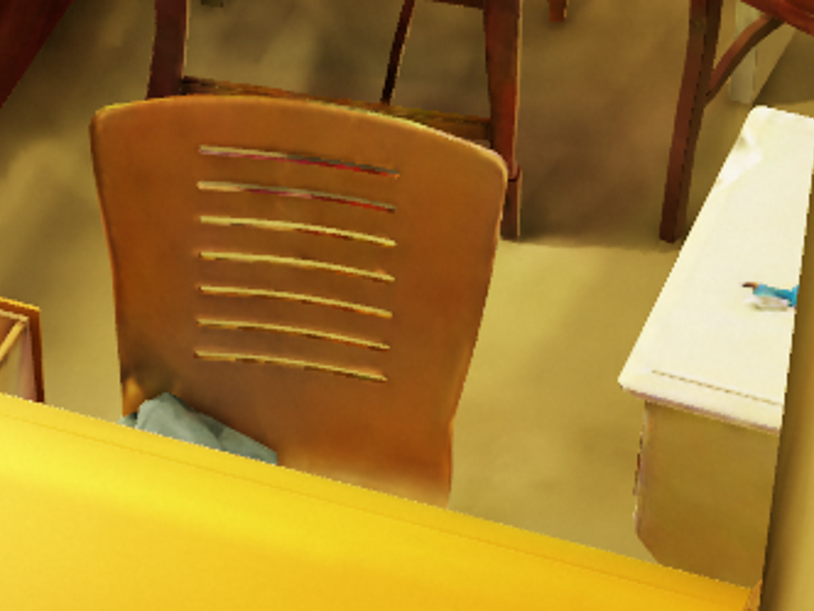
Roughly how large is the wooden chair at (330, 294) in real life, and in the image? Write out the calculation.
True size ≈ 40.3 cm
Edges: (108, 253), (480, 323)
Size in pixels = √((480 - 108)² + (323 - 253)²) = 379 px
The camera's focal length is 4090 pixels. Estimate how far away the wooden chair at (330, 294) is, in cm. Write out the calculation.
Distance from the camera = focal length · true size / size in pixels = 4090 · 40.3 / 379 = 434.9 cm
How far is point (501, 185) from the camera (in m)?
4.17
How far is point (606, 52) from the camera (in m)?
5.57
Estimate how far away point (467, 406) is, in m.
5.10
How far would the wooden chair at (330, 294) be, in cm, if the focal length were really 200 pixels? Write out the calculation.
Distance from the camera = focal length · true size / size in pixels = 200 · 40.3 / 379 = 21.3 cm
